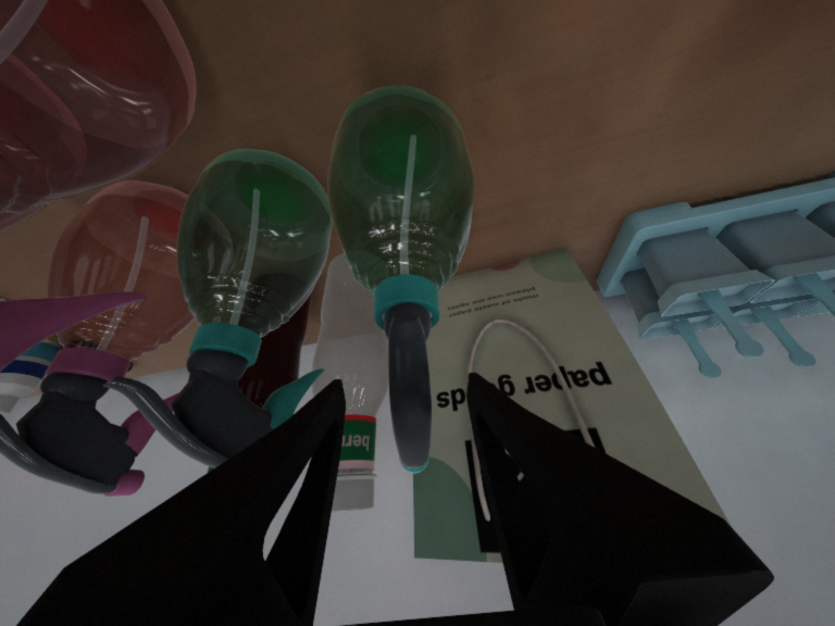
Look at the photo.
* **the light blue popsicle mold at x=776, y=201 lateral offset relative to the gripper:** Right: 298 millimeters.
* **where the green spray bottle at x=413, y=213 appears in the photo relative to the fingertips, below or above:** Above.
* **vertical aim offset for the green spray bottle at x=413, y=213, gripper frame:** Up: 61 millimeters.
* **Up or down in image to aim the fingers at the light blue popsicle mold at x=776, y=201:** Up.
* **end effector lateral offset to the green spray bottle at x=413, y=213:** Right: 5 millimeters.
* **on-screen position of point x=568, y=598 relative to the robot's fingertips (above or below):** Below.
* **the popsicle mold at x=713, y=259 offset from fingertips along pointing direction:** 122 millimeters.
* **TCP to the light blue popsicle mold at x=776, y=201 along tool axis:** 137 millimeters.
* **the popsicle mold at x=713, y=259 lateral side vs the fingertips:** Right.
